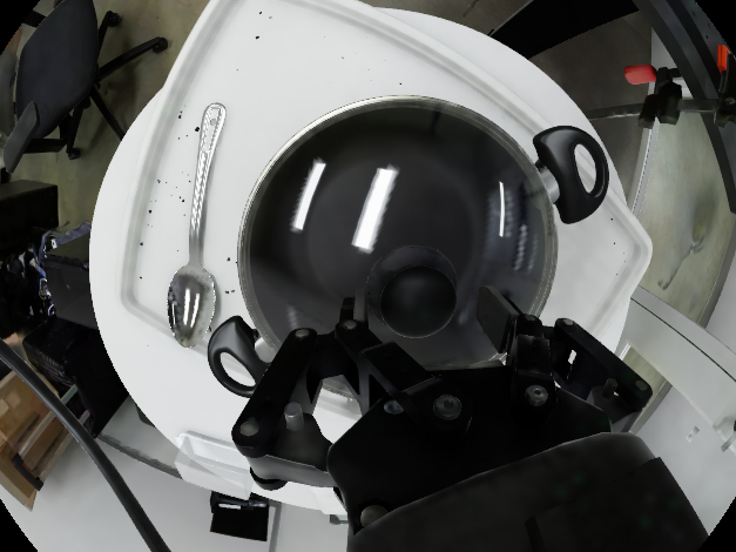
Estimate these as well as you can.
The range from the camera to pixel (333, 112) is 16cm.
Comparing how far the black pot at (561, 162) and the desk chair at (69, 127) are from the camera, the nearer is the black pot.
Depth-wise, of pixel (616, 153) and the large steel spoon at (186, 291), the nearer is the large steel spoon at (186, 291).
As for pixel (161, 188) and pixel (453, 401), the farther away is pixel (161, 188).
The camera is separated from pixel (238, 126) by 25cm.
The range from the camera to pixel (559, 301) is 34cm.
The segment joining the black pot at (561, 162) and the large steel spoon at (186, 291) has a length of 41cm.
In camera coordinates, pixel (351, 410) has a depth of 37cm.
